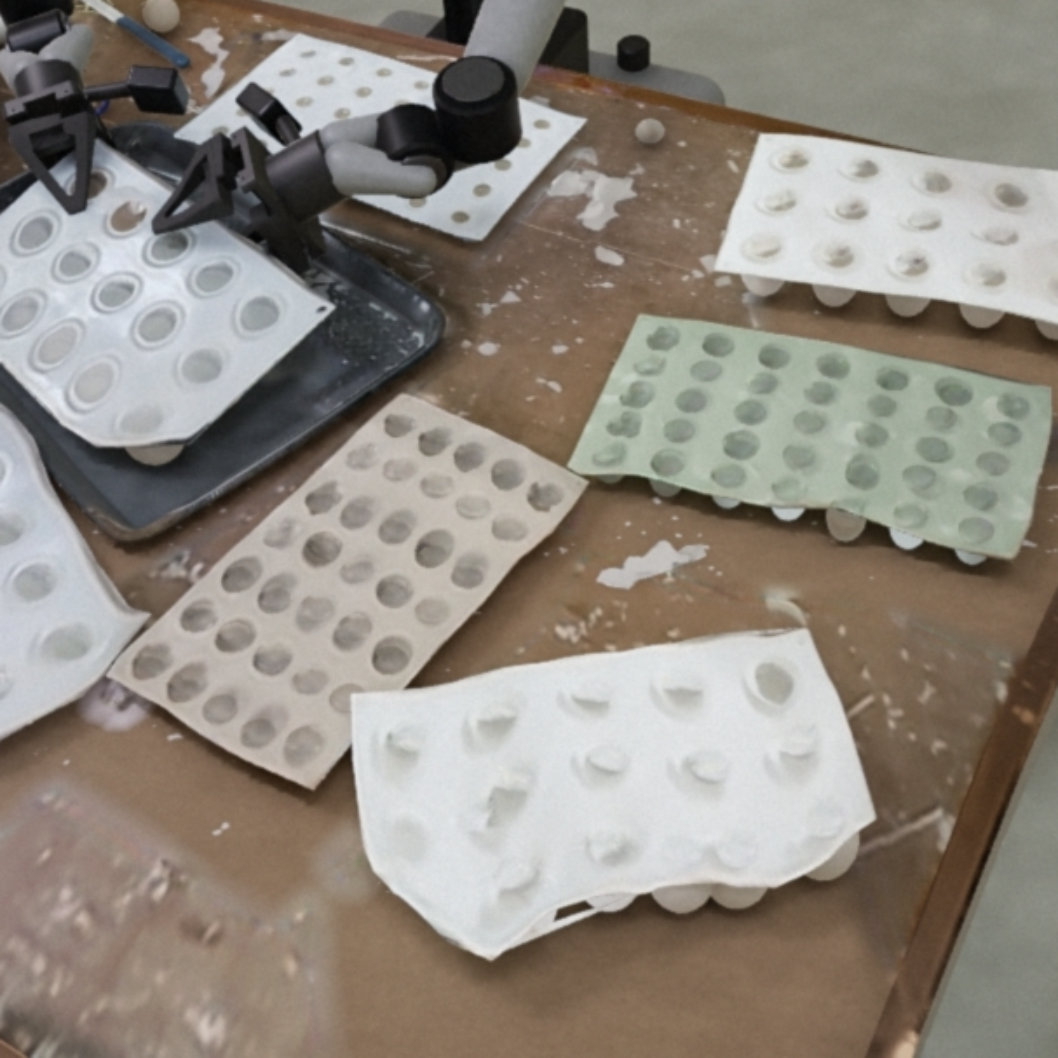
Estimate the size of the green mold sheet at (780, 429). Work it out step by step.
Actual size ≈ 31.3 cm
Endpoints: (599, 394), (1040, 480)
Size in the image = √((1040 - 599)² + (480 - 394)²) = 449 px
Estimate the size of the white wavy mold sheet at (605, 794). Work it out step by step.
Actual size ≈ 29.1 cm
Endpoints: (362, 837), (857, 751)
Size in the image = √((857 - 362)² + (837 - 751)²) = 502 px
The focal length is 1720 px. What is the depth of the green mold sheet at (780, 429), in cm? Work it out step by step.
Distance from the camera = focal length · actual size / size in the image = 1720 · 31.3 / 449 = 119.9 cm
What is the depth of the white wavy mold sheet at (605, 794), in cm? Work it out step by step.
Distance from the camera = focal length · actual size / size in the image = 1720 · 29.1 / 502 = 99.7 cm
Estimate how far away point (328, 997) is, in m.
0.971
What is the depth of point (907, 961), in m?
0.950
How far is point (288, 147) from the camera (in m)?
1.302
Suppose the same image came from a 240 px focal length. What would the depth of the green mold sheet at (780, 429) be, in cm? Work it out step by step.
Distance from the camera = focal length · actual size / size in the image = 240 · 31.3 / 449 = 16.7 cm
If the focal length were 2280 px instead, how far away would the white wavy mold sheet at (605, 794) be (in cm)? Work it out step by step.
Distance from the camera = focal length · actual size / size in the image = 2280 · 29.1 / 502 = 132.2 cm
